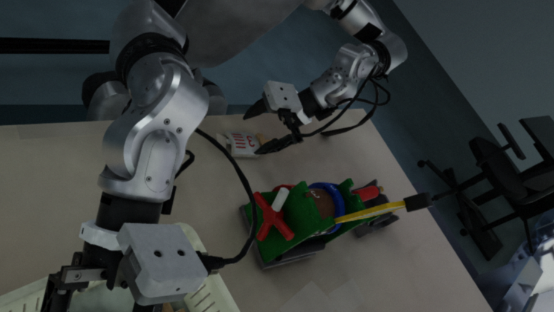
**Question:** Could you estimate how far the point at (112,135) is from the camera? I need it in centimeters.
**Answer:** 30.5 centimetres, roughly.

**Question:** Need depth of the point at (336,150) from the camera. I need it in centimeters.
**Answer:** 91.7 centimetres from the camera.

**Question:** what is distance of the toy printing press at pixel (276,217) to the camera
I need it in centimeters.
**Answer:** Around 54.2 centimetres.

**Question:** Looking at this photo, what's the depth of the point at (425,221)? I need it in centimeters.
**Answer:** Estimated at 99.1 centimetres.

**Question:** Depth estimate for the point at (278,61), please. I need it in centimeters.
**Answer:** It's 260.9 centimetres away.

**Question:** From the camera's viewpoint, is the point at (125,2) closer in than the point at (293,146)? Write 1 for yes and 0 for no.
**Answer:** 0

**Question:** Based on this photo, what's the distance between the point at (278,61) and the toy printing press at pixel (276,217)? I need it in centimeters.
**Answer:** I get 219.1 centimetres.

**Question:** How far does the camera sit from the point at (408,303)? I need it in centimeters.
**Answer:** It's roughly 76.9 centimetres from the lens.

